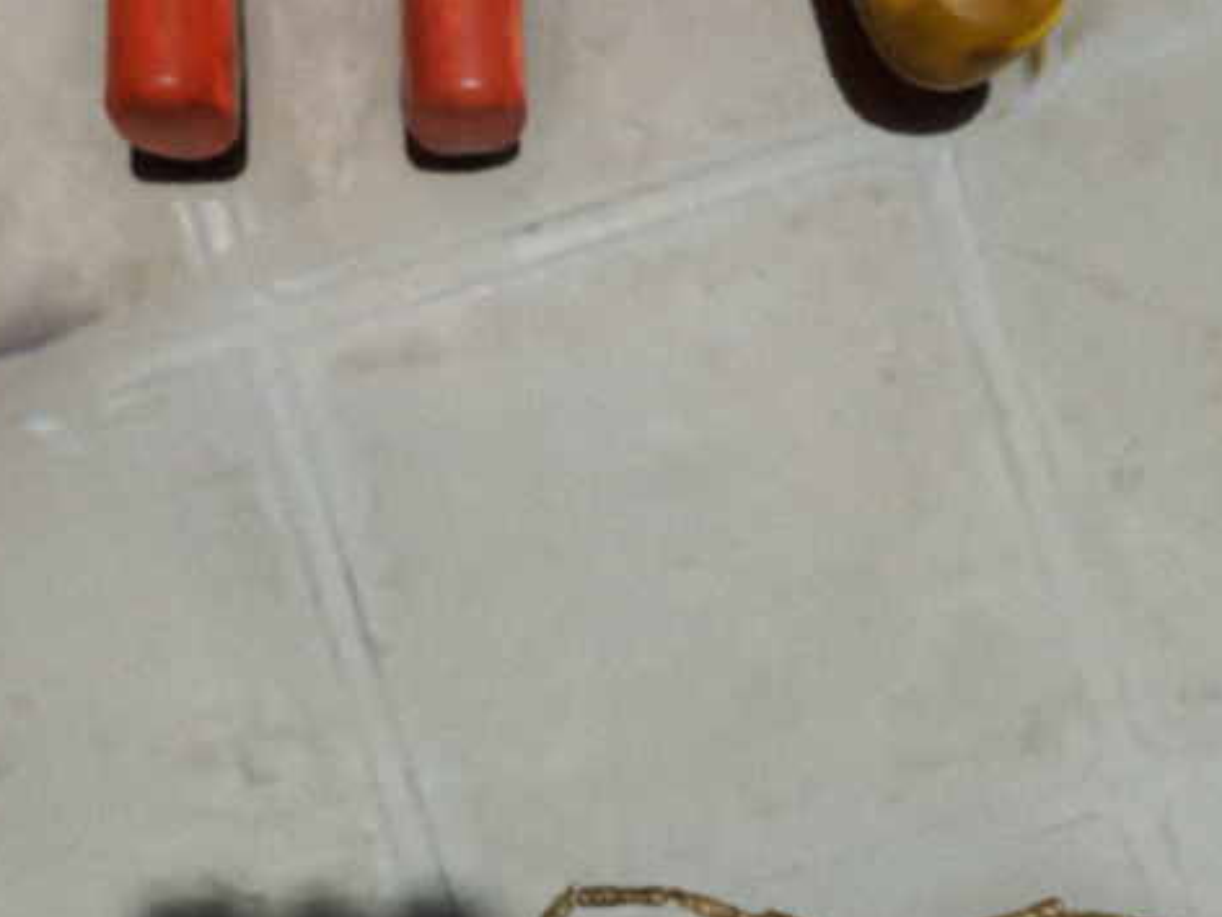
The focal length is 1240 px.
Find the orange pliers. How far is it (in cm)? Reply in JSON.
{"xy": [192, 73], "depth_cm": 14.4}
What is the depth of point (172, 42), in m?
0.143
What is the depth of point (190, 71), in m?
0.144
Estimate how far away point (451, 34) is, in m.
0.146
